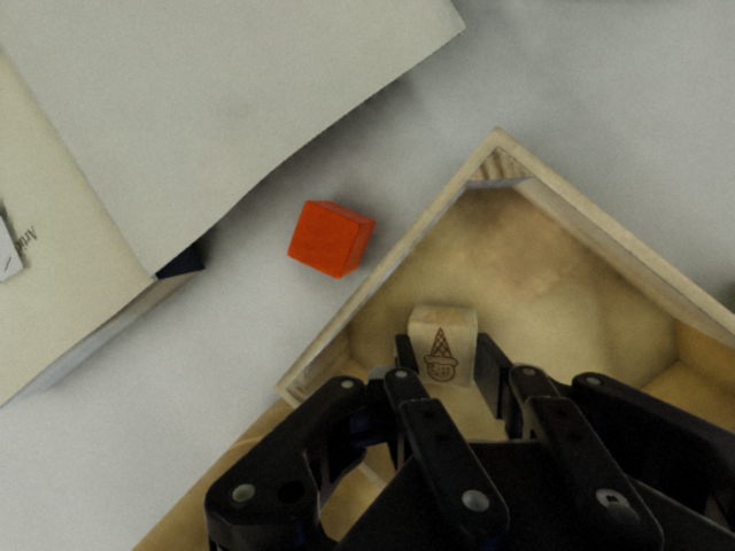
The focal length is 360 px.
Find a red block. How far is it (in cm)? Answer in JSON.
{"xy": [347, 238], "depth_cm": 16.4}
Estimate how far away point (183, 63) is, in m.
0.16
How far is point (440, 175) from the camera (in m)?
0.18
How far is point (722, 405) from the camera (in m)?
0.13
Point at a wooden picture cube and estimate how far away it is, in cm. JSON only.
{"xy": [443, 327], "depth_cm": 15.6}
